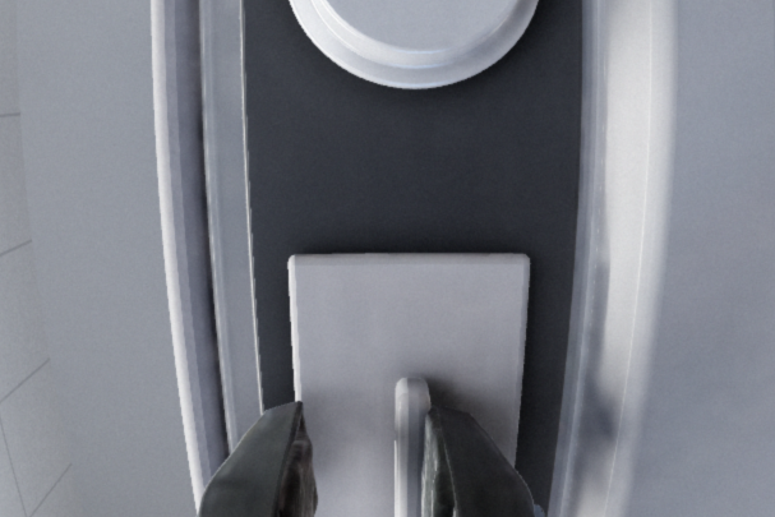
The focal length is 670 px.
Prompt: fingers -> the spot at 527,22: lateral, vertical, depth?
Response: 3.0 centimeters right, 8.9 centimeters up, 0.6 centimeters forward

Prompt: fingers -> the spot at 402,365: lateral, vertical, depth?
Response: 0.7 centimeters right, 1.8 centimeters up, 0.6 centimeters forward

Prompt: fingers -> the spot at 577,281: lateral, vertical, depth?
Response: 4.6 centimeters right, 3.5 centimeters up, 1.3 centimeters forward

